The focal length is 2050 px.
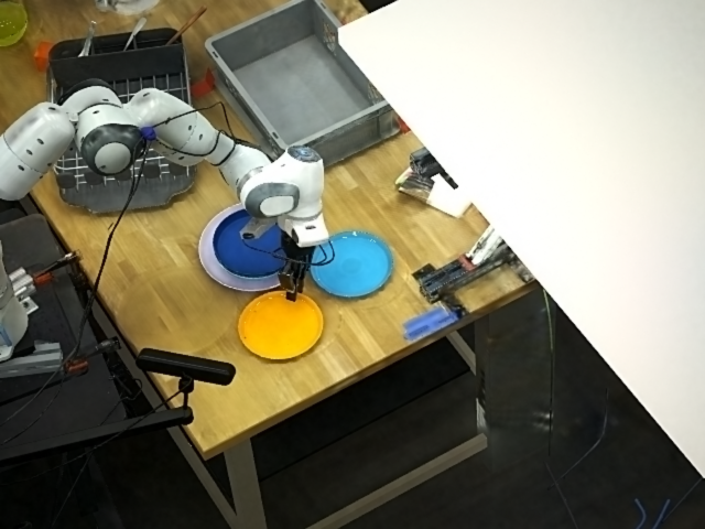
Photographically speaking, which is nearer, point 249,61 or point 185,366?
point 185,366

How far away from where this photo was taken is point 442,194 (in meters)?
4.46

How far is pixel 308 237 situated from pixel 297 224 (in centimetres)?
3.9

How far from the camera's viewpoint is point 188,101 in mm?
4528

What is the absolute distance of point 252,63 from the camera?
4.75 metres

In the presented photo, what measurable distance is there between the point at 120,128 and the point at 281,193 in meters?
0.41

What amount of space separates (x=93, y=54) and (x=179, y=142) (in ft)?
2.58

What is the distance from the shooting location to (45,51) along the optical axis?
4748 millimetres

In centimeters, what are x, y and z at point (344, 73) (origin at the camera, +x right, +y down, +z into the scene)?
(-1.9, -43.9, 471.5)

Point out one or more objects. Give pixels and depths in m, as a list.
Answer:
- yellow orange plate [278,327]: 4.279 m
- cutlery caddy [98,61]: 4.605 m

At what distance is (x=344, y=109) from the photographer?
15.244ft

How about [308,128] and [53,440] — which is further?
[308,128]

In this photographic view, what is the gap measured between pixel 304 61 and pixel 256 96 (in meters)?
0.15

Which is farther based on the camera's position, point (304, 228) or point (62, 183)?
point (62, 183)

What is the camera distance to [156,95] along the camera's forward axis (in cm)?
387.6

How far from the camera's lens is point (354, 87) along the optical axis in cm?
468.6

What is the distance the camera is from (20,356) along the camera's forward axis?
4.15 meters

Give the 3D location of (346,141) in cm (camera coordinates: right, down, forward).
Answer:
(-1.3, -27.1, 453.4)
